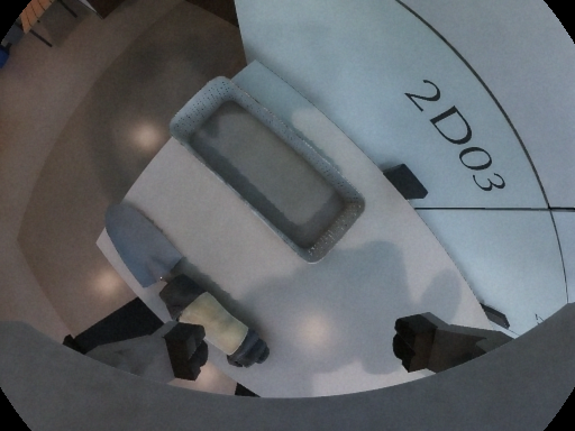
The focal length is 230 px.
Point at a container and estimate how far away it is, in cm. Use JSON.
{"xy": [263, 182], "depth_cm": 30.1}
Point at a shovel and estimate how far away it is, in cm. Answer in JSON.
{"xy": [221, 329], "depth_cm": 25.4}
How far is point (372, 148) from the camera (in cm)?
29.6
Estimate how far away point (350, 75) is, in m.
0.200
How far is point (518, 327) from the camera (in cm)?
24.7
